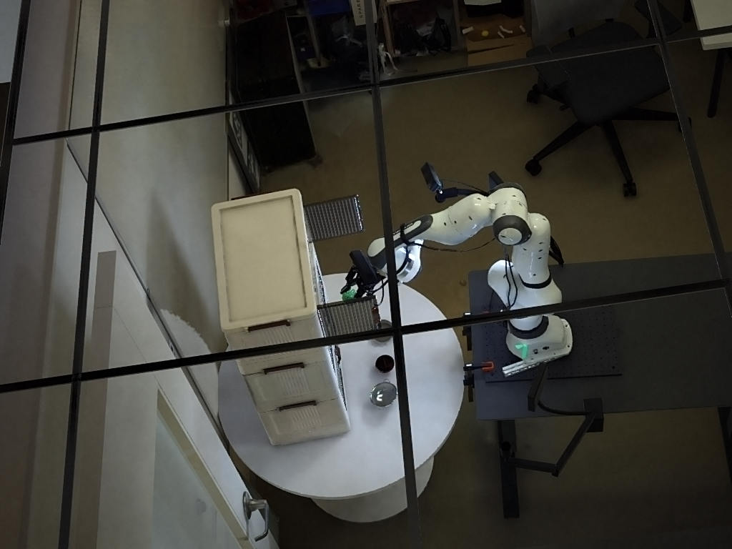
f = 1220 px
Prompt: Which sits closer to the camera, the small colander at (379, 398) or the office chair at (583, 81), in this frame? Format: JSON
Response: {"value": "small colander"}

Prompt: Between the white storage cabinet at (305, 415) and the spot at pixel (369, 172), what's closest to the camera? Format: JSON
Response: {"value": "white storage cabinet at (305, 415)"}

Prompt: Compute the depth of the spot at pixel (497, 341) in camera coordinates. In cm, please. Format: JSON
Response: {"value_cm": 422}

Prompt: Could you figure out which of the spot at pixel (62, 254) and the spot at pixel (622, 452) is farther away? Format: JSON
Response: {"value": "spot at pixel (622, 452)"}

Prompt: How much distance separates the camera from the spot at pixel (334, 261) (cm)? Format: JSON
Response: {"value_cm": 561}

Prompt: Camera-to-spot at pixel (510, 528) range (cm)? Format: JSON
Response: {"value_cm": 481}

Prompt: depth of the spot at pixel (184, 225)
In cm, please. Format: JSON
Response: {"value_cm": 427}

